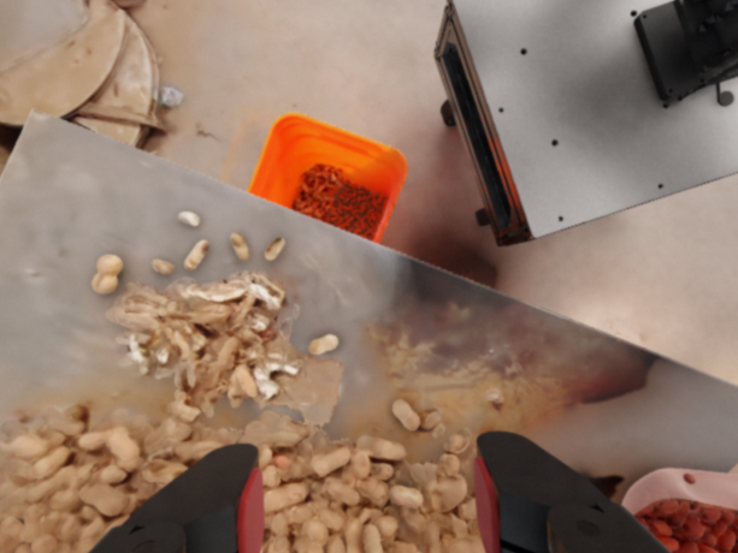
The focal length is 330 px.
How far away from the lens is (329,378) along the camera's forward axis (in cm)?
28.6

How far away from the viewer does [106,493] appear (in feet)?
0.884

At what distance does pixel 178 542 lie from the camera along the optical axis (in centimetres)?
9.9

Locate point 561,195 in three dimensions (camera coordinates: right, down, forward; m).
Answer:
(0.369, -0.157, 0.629)

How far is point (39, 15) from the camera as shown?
1040 millimetres

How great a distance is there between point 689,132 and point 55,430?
1.033 meters

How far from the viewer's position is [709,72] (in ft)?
1.994

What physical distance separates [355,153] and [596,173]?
0.506 m

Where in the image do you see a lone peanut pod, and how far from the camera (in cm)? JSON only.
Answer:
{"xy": [110, 284], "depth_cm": 27.9}

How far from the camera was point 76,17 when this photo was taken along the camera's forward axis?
104.1 centimetres

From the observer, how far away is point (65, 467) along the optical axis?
285mm

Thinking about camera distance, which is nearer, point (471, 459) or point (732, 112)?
point (471, 459)

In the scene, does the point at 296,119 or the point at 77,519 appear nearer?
the point at 77,519

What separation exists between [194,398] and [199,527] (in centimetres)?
19.8

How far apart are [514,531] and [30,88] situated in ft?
5.471

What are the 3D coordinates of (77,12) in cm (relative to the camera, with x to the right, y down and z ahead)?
(-94.7, -86.0, 104.0)

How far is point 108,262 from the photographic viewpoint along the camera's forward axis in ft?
0.903

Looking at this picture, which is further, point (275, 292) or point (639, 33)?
point (639, 33)
